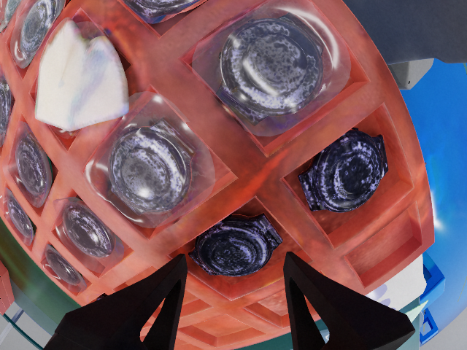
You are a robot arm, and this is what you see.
pixel (360,209) camera range (cm) ... 11.3
hand lateral shift for pixel (402,25) (cm; use signs: + is right) ... +21.8
fingertips → pixel (390,203) (cm) ... 10.2
pixel (360,209) vertical offset from gripper line, tool frame (cm; count down as positive) ... -2.3
pixel (360,209) lateral offset from jaws (cm; positive means right) ... +8.2
